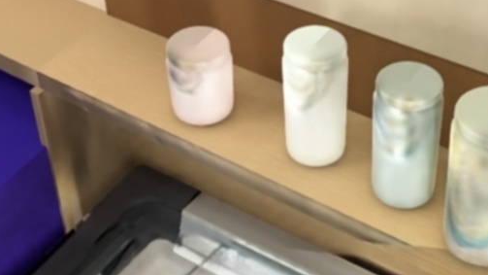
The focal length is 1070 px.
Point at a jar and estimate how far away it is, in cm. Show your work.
Location: (188, 51)
Edges: (195, 26), (205, 124)
Size in pixels = √((205 - 195)² + (124 - 26)²) = 99 px
True size ≈ 12.5 cm
Depth = focal length · true size / size in pixels = 1070 · 12.5 / 99 = 135.1 cm
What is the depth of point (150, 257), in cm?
168.8
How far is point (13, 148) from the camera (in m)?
1.564
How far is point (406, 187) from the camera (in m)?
1.205
